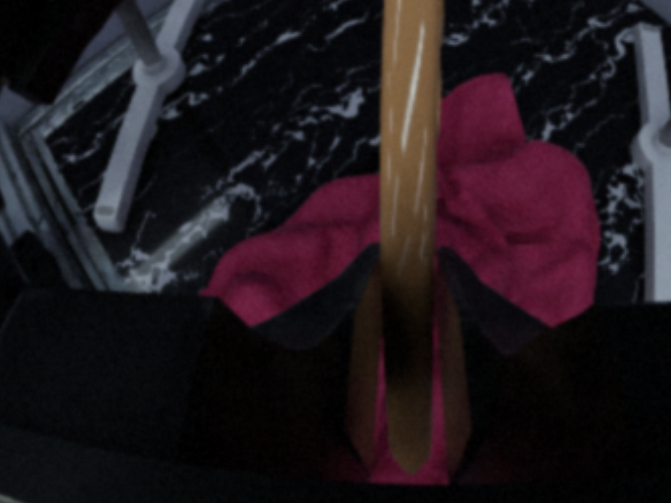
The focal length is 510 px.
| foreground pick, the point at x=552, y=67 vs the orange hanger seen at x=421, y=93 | The orange hanger seen at x=421, y=93 |
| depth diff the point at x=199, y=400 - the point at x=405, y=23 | -7.5 cm |
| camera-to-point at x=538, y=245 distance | 43.6 cm |
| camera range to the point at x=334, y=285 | 10.5 cm |
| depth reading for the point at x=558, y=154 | 42.7 cm |
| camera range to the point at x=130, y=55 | 60.0 cm |
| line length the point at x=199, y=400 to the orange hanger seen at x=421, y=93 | 9.4 cm |
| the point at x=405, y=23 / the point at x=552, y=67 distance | 49.0 cm |
